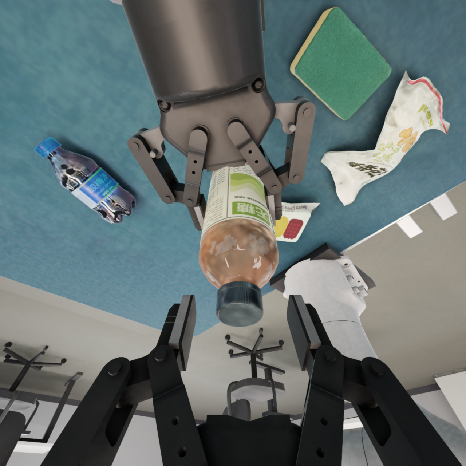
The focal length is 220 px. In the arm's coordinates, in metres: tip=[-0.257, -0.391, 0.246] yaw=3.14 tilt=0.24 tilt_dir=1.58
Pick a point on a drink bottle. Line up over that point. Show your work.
Drink bottle: pixel (97, 194)
Where the gripper would land: (237, 180)
Error right in the picture ≈ -0.214 m
Error up in the picture ≈ -0.044 m
Picture right, in the arm's axes = (cos(yaw), sin(yaw)) = (cos(3.14), sin(3.14)) = (-1.000, 0.002)
Picture up, in the arm's axes = (-sin(yaw), cos(yaw)) = (-0.002, -1.000)
Move = error right * picture right + error up * picture up = -0.214 * (-1.000, 0.002) + (-0.044) * (-0.002, -1.000) = (0.214, 0.044) m
Goal = tip + move = (-0.257, -0.391) + (0.214, 0.044) = (-0.043, -0.347) m
Length of the move = sqrt(0.214^2 + 0.044^2) = 0.218 m
Lined up to begin with (within 0.02 m)? 0.218 >= 0.02, so no
